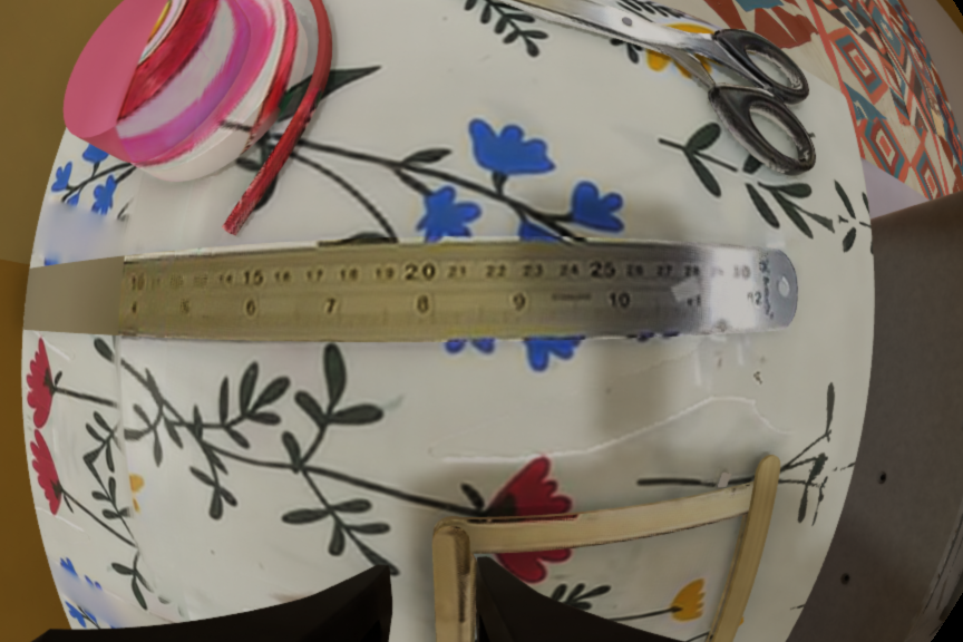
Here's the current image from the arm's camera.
Up/down to aim the jaws at the black handled scissors near x=621, y=22 (camera frame) ... Up.
tip-to-steel ruler near x=140, y=287 offset ... Left by 0.104 metres, then up by 0.073 metres, then forward by 0.025 metres.
forward distance from the fingertips along the gripper's axis to the black handled scissors near x=621, y=22 ... 0.023 metres.
the ribbon roll near x=221, y=134 vertical offset from gripper line, gripper frame ... Up by 0.119 metres.
